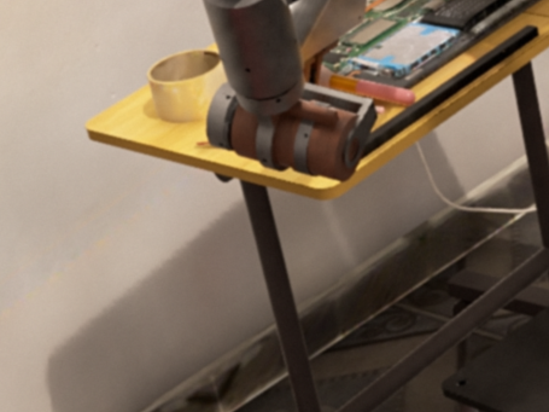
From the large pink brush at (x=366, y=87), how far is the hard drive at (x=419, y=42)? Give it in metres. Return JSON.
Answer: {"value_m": 0.11}
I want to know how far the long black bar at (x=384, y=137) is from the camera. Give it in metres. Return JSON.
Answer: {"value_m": 2.54}
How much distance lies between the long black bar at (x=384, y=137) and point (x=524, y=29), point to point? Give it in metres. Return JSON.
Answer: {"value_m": 0.26}
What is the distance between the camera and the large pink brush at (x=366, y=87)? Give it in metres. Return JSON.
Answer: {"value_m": 2.64}
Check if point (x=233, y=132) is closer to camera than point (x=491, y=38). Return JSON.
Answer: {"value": true}
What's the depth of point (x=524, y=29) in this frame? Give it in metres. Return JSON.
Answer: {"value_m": 2.69}
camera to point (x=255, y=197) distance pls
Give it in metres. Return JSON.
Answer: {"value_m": 2.67}
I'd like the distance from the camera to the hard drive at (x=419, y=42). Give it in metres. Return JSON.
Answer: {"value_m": 2.71}
